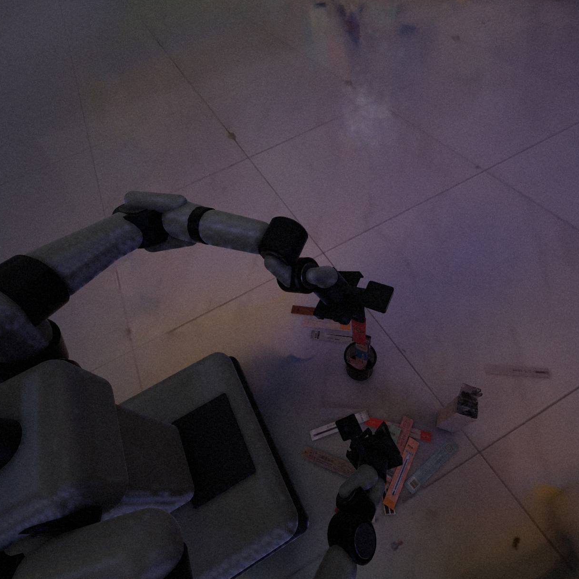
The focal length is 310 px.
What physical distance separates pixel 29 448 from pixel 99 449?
74mm

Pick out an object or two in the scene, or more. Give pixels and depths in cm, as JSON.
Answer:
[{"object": "light blue pen packet", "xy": [446, 453], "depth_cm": 79.5}, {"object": "peach pen packet", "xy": [389, 497], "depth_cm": 75.6}, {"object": "beige pen packet", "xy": [312, 452], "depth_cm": 84.7}]

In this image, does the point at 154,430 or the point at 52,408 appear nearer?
the point at 52,408

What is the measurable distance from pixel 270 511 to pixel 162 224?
612 millimetres

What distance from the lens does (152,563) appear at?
291 millimetres

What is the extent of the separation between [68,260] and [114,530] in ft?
1.133

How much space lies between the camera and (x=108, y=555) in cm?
29.1

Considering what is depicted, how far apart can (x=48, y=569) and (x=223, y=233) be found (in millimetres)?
429

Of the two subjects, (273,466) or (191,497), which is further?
(273,466)

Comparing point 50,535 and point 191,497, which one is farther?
point 191,497

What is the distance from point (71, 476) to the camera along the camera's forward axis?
340 millimetres

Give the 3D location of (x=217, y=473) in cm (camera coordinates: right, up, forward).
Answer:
(-16.1, -40.9, 68.4)

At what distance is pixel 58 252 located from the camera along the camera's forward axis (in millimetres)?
444

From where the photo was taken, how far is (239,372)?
91.0 cm

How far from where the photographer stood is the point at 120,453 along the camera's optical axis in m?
0.431

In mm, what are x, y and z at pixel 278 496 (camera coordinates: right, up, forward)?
(-24, -441, 653)

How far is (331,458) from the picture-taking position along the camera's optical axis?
829mm

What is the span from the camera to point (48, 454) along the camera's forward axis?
34.4cm
